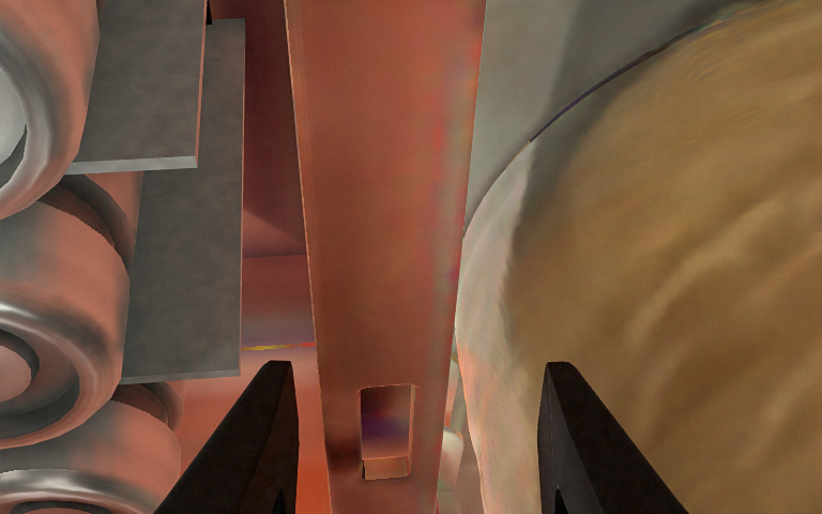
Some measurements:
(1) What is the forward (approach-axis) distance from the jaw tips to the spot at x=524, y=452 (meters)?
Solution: 0.041 m
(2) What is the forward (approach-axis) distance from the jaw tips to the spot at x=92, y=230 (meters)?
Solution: 0.006 m
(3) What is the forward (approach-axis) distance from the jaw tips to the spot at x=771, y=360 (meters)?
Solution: 0.025 m
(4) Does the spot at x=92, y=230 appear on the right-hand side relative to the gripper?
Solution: No
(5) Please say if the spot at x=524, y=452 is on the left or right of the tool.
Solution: Right
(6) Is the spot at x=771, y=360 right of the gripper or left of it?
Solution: Right
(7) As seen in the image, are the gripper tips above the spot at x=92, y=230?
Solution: No
